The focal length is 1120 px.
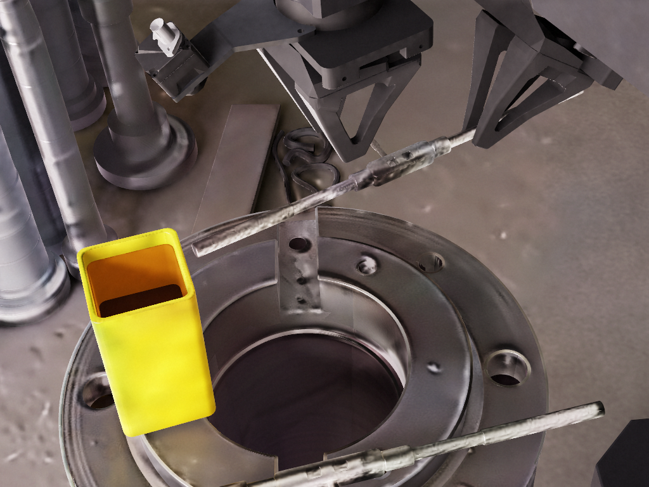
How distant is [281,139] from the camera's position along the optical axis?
2.231 metres

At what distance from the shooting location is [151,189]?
7.043 feet

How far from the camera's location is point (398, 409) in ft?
1.981

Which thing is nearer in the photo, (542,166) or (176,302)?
(176,302)

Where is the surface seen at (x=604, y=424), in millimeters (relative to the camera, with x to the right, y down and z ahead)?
(434, 281, 1737)

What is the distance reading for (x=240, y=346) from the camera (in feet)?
2.277

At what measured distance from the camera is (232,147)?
2.184m

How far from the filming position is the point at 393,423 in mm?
598

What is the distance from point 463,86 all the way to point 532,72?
5.537ft

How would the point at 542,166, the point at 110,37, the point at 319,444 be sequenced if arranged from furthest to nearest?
the point at 542,166
the point at 110,37
the point at 319,444

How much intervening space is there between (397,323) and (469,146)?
1.584 metres

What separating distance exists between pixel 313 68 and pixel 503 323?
0.657 feet

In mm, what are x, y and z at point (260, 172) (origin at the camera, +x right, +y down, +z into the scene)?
(-122, -134, 2130)

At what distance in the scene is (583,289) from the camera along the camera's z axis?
6.322 ft

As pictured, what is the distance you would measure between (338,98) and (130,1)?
4.699 ft

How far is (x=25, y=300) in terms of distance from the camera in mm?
1902

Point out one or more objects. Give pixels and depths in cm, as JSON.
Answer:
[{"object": "yellow square box", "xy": [158, 292], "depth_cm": 58.8}, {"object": "grey pipe", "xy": [71, 167], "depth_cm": 181.7}, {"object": "long silver tap wrench", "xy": [398, 457], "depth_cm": 56.9}, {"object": "flat beam", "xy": [249, 144], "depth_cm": 218.7}]

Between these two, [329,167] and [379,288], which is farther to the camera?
[329,167]
